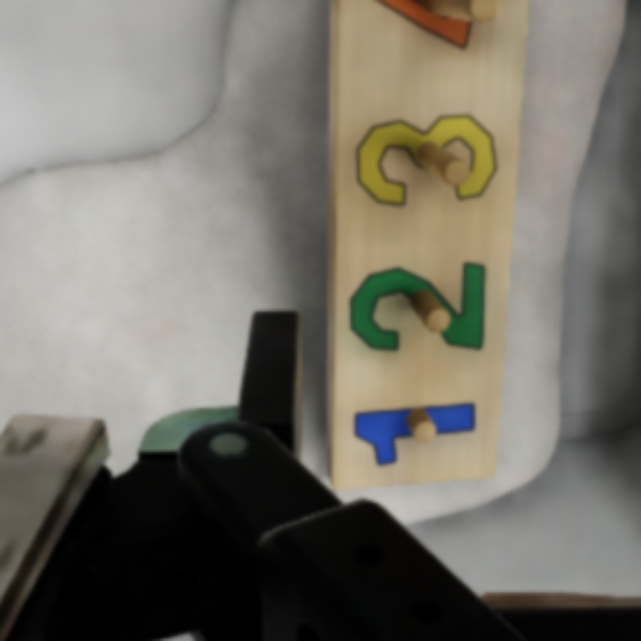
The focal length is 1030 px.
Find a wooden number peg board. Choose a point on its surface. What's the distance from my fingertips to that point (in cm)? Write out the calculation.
Where the fingertips would meet: pixel (510, 349), depth ≈ 17.2 cm
Wooden number peg board: pixel (406, 257), depth ≈ 30.1 cm
Ahead = object depth - fingertip depth = 30.1 - 17.2 = 12.9 cm
Right of the fingertips ≈ -1.4 cm
Down from the fingertips ≈ -2.6 cm
Distance = sqrt(ahead^2 + right^2 + down^2) = sqrt(12.9^2 + (-1.4)^2 + (-2.6)^2) = 13.2 cm
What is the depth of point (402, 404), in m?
0.32
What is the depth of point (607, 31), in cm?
30.9
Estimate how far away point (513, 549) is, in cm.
35.4
